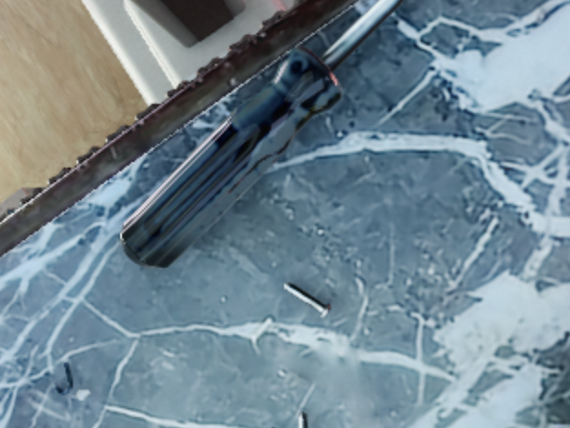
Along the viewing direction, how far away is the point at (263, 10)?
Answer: 74.1 cm
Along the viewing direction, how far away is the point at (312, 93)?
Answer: 9.5 cm
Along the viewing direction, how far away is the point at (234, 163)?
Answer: 10.0 cm
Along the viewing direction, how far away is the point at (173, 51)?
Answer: 77.3 cm
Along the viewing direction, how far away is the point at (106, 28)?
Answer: 82.3 cm
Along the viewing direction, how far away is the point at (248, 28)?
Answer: 75.0 cm
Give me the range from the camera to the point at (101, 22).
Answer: 82.6 cm
